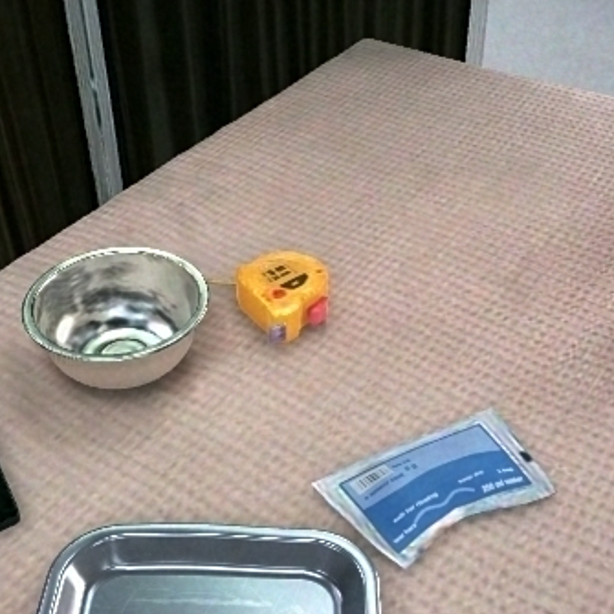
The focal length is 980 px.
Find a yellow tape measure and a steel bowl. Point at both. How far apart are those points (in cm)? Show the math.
Yellow tape measure: pixel (297, 281), depth ≈ 76.3 cm
Steel bowl: pixel (94, 321), depth ≈ 77.0 cm
Difference across the image ≈ 16.2 cm
Depth difference = 77.0 - 76.3 = 0.7 cm
Distance = √(difference across the image² + depth difference²) = √(16.2² + 0.7²) = 16.2 cm
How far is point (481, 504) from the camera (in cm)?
61.6
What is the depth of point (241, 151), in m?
0.99
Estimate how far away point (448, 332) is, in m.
0.76
